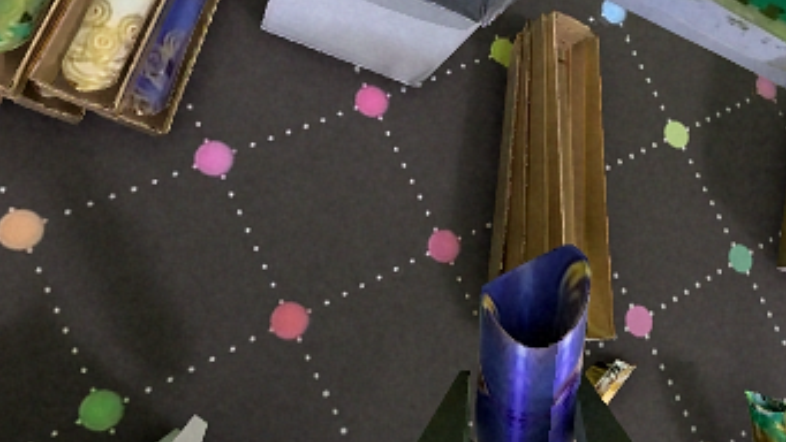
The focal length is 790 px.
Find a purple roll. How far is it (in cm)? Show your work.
Position in the image: (531, 429)
Edges: (475, 423), (573, 428)
Size in pixels = sqrt((573 - 475)**2 + (428 - 423)**2) = 98 px
Physical size ~ 1.7 cm
Distance from the camera = focal length * physical size / size in pixels = 790 * 1.7 / 98 = 13.7 cm
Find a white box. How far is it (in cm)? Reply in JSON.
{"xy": [393, 33], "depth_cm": 29.8}
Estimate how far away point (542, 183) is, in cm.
31.0
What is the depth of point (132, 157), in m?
0.29
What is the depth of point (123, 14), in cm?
26.6
